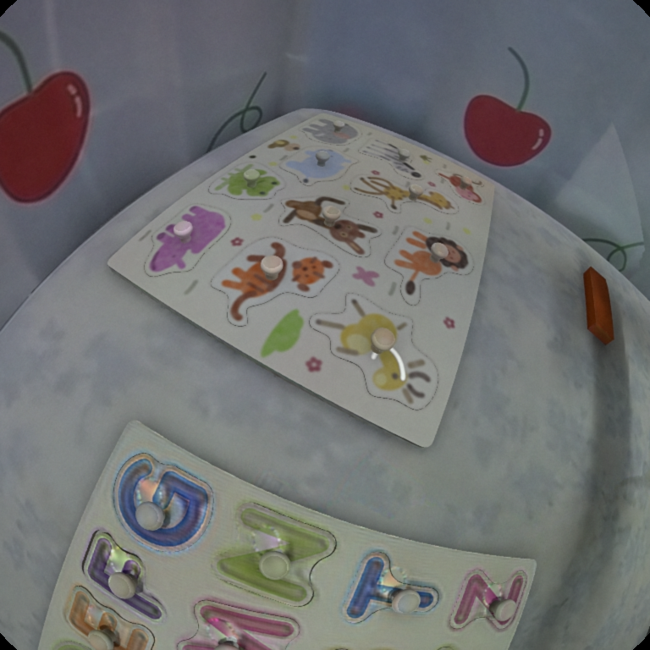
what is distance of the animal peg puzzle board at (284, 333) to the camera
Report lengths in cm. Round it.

16 cm

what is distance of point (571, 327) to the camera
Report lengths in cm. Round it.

21 cm

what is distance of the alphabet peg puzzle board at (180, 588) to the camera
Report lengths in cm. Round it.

9 cm

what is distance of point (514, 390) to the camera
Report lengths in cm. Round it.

17 cm

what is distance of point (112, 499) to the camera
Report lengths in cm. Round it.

10 cm

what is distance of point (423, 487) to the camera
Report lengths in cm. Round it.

13 cm

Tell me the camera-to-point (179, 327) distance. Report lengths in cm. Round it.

16 cm

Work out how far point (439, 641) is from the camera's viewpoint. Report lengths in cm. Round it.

8 cm

